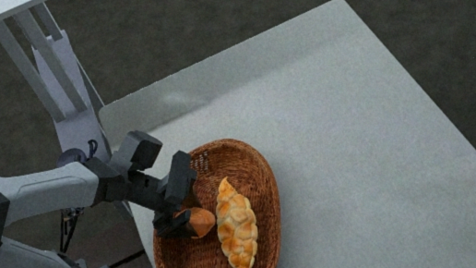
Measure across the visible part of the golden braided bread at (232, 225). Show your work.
True size ≈ 7.3 cm
Endpoints: (217, 227), (255, 224)
Size in the image = √((255 - 217)² + (227 - 224)²) = 38 px
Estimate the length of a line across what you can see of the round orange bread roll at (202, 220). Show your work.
True size ≈ 5.3 cm
Endpoints: (194, 208), (209, 230)
Size in the image = √((209 - 194)² + (230 - 208)²) = 27 px
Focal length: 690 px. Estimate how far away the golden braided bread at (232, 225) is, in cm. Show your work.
Depth = focal length × true size / size in the image = 690 × 7.3 / 38 = 132.6 cm
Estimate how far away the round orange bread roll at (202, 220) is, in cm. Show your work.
Depth = focal length × true size / size in the image = 690 × 5.3 / 27 = 135.4 cm
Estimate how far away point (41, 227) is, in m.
2.388
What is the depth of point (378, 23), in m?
2.688
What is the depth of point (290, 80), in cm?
156.4
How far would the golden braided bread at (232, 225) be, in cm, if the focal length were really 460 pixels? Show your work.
Depth = focal length × true size / size in the image = 460 × 7.3 / 38 = 88.4 cm
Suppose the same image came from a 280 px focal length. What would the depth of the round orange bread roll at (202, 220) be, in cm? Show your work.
Depth = focal length × true size / size in the image = 280 × 5.3 / 27 = 55.0 cm
